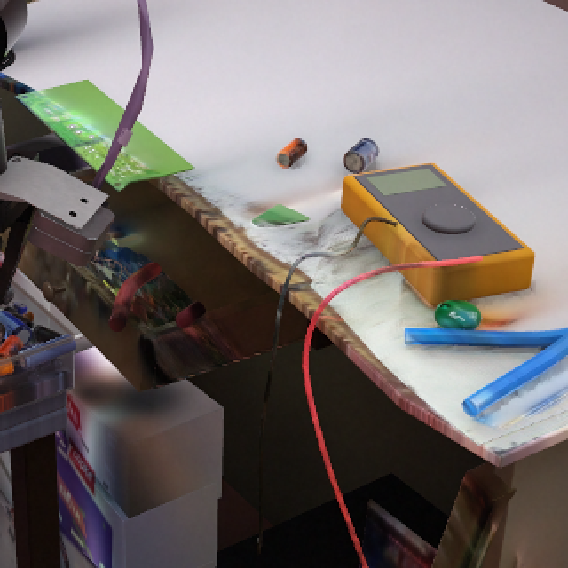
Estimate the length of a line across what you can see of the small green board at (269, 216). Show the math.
Physical span ~ 3.2 cm
Endpoints: (252, 219), (298, 212)
Apparent span = sqrt((298 - 252)**2 + (219 - 212)**2) = 47 px
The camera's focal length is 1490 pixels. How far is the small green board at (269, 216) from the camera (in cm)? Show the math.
Distance from the camera = focal length * physical span / apparent span = 1490 * 3.2 / 47 = 101.4 cm
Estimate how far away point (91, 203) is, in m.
0.928
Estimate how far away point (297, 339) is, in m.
1.239
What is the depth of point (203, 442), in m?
1.427
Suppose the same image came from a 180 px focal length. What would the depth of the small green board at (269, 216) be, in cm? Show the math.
Distance from the camera = focal length * physical span / apparent span = 180 * 3.2 / 47 = 12.3 cm
